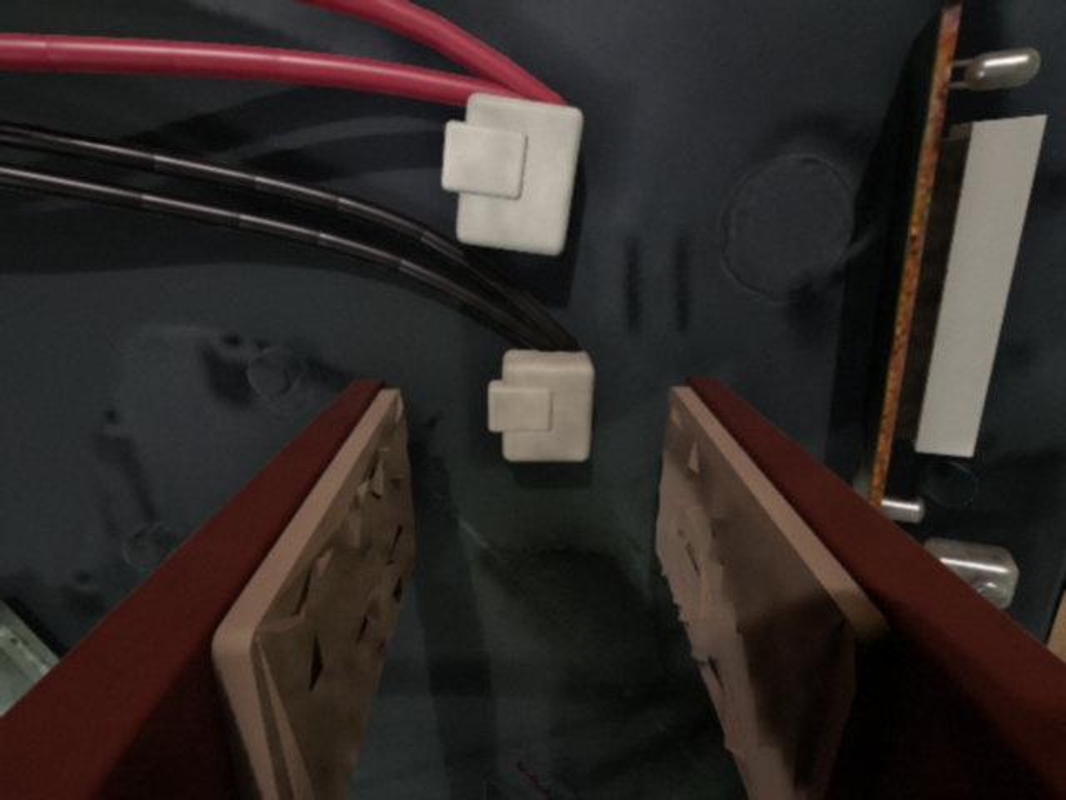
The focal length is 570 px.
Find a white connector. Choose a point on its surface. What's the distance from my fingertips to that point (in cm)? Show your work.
Where the fingertips would meet: pixel (535, 472), depth ≈ 6.9 cm
White connector: pixel (530, 424), depth ≈ 7.1 cm
Ahead = object depth − fingertip depth = 7.1 − 6.9 = 0.2 cm
Right of the fingertips ≈ -0.1 cm
Down from the fingertips ≈ -0.6 cm
Total distance = √(ahead² + right² + down²) = √(0.2² + (-0.1)² + (-0.6)²) = 0.6 cm
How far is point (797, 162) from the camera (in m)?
0.068
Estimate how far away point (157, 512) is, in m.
0.085
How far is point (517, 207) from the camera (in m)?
0.063
